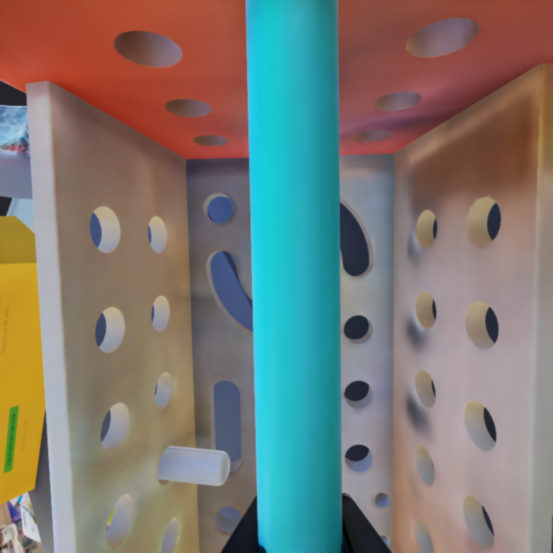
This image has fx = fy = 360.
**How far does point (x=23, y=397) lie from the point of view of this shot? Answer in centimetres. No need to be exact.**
48 centimetres.

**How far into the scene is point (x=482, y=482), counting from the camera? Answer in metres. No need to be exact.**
Somewhere near 0.12 metres.

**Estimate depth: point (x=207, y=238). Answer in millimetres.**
The depth is 186 millimetres.

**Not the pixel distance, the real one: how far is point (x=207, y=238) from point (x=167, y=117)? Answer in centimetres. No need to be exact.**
The distance is about 7 centimetres.

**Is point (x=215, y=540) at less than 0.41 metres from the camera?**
yep

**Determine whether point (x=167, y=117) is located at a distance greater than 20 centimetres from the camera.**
nope

